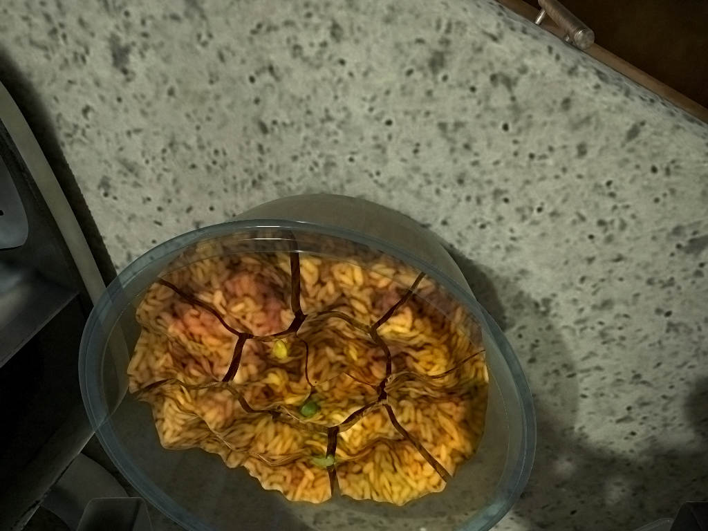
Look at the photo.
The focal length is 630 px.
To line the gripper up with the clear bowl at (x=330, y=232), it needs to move 15 millimeters left.
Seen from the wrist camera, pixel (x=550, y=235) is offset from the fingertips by 69 millimeters right.
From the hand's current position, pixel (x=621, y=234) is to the right.
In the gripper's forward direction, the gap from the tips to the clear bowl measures 91 millimeters.
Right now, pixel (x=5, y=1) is 232 millimeters from the gripper tips.
